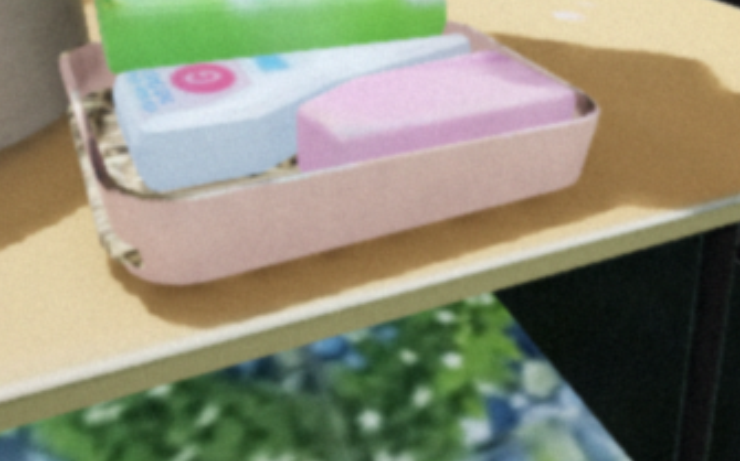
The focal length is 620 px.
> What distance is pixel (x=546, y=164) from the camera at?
13.0 centimetres.
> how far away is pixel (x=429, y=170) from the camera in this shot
11.6 centimetres.
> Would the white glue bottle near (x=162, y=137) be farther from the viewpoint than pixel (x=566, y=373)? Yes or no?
No.
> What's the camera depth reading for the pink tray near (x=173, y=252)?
10.3 centimetres.
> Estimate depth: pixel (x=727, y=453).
39.7 centimetres.
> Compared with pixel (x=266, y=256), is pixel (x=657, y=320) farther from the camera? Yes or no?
Yes.
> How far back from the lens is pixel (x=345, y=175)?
10.8 centimetres.
